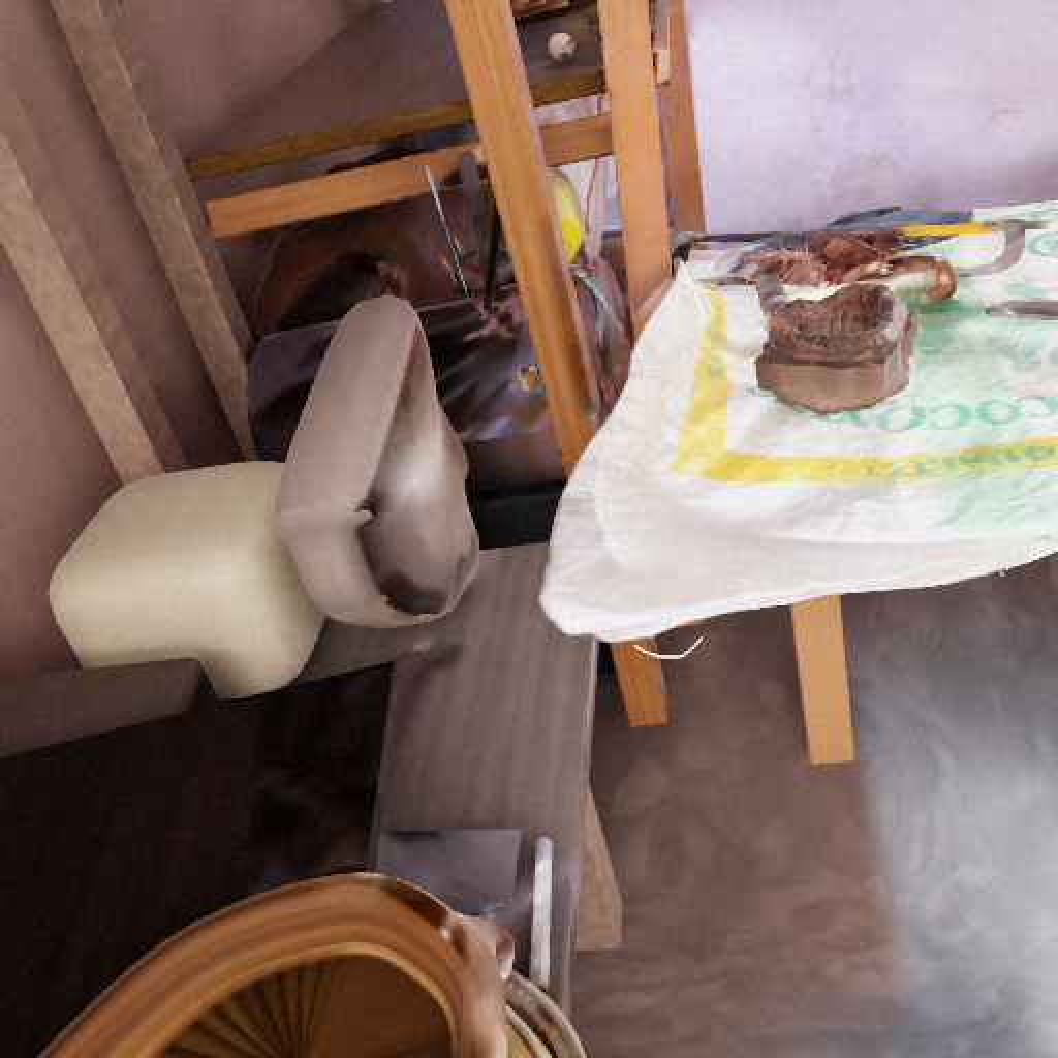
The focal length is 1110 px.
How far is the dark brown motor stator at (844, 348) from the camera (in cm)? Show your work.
Actual size ≈ 14.7 cm
Opposite edges: (754, 363), (919, 336)
Size in the image = √((919 - 754)² + (363 - 336)²) = 167 px
Depth = focal length × actual size / size in the image = 1110 × 14.7 / 167 = 97.7 cm
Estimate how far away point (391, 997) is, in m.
0.460
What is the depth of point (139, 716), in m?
0.699
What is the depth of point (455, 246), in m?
1.382
